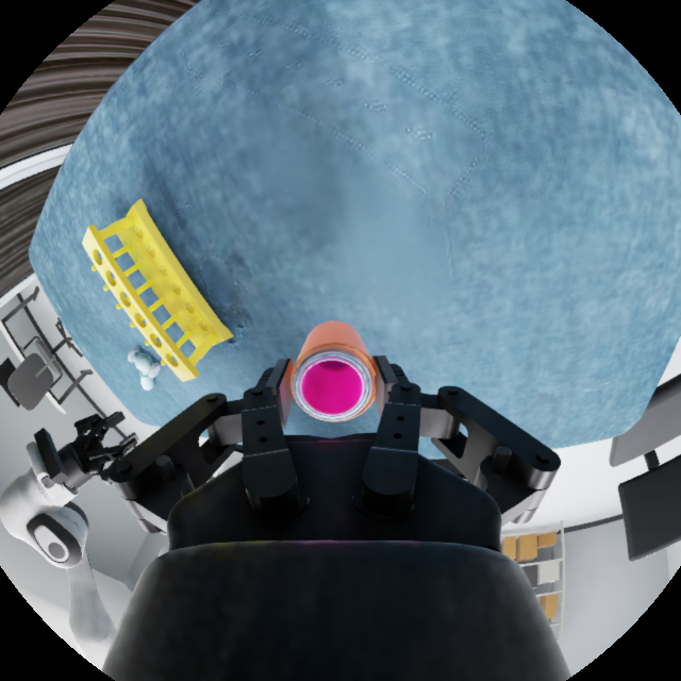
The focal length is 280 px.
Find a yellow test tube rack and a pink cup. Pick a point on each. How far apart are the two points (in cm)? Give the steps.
Yellow test tube rack: pixel (180, 295), depth: about 33.3 cm
Pink cup: pixel (334, 376), depth: about 17.7 cm
Offset across the image: about 22.7 cm
Depth offset = 33.3 - 17.7 = 15.6 cm
Distance = sqrt(offset across the image^2 + depth offset^2) = sqrt(22.7^2 + 15.6^2) = 27.5 cm
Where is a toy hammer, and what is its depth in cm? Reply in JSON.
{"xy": [132, 356], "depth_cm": 46.8}
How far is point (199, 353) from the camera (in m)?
0.336
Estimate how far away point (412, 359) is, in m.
0.320
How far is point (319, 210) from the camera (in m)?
0.240
